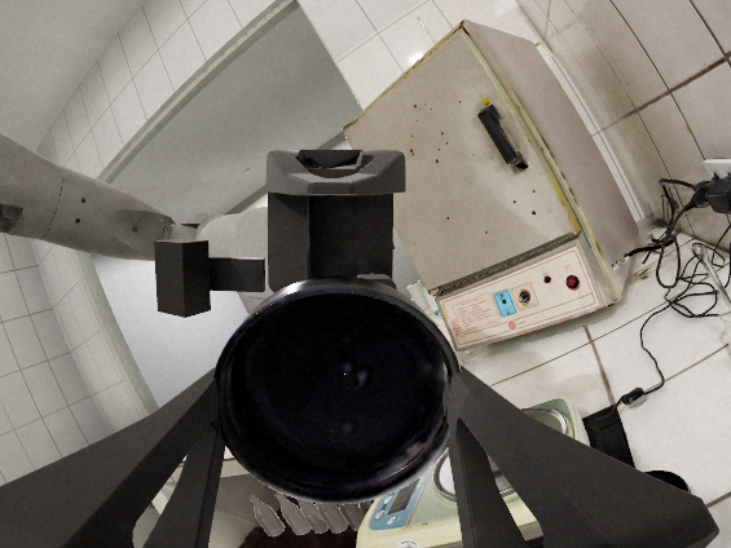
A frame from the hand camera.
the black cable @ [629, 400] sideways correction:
Right: 28.8 cm.
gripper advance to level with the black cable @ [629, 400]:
15.4 cm.
